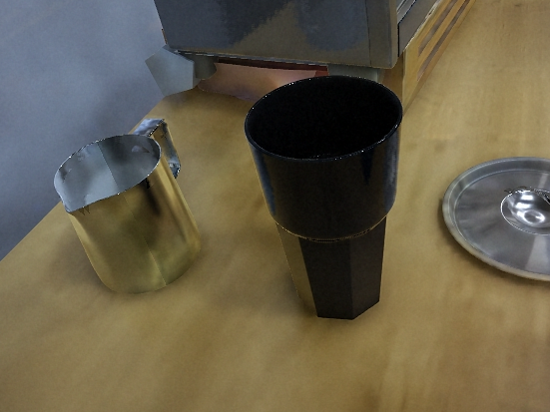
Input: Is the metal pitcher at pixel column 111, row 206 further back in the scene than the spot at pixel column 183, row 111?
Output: No
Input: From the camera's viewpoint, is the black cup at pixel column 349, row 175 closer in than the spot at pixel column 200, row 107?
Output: Yes
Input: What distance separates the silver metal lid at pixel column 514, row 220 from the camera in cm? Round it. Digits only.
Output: 33
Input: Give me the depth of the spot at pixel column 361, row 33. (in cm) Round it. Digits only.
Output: 37
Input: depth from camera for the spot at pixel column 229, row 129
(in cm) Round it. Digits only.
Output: 48
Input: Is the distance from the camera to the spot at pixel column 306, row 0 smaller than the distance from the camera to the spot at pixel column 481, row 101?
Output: Yes
